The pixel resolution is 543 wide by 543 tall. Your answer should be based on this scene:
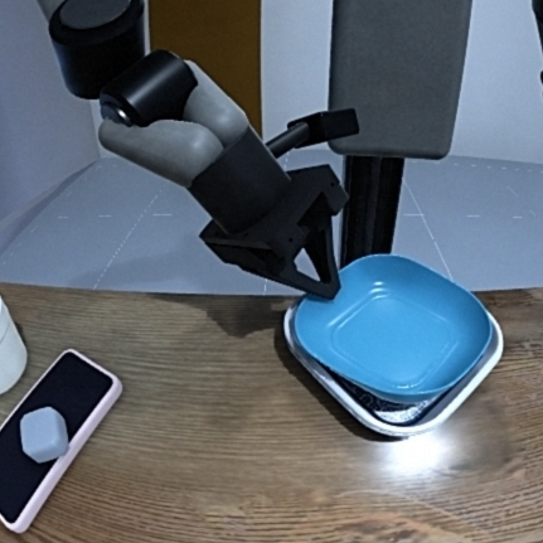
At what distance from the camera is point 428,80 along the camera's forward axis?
0.345 metres

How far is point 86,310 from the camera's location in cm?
34.3

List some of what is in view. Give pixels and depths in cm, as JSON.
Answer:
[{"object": "phone", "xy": [64, 391], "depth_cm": 25.4}, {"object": "small rounded grey block", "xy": [49, 423], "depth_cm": 20.8}, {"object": "blue dish", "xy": [412, 343], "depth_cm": 25.3}]

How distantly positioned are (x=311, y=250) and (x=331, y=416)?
0.127 meters

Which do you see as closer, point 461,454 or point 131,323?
point 461,454

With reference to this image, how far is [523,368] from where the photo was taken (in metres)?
0.241

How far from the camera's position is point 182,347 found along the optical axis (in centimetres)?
30.2

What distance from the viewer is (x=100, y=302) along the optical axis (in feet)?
1.151

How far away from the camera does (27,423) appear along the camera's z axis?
20.6 cm

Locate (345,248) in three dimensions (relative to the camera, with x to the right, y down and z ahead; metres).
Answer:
(0.140, -0.043, 0.661)

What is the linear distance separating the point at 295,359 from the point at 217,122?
188mm

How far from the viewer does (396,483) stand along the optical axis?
0.194 metres

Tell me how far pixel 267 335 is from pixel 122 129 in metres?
0.200

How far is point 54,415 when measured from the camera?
0.709 feet

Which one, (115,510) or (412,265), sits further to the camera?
(412,265)

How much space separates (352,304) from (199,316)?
0.141 meters

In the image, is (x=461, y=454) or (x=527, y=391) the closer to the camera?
(x=461, y=454)

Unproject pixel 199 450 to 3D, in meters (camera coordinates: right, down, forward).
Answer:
(-0.055, 0.125, 0.228)
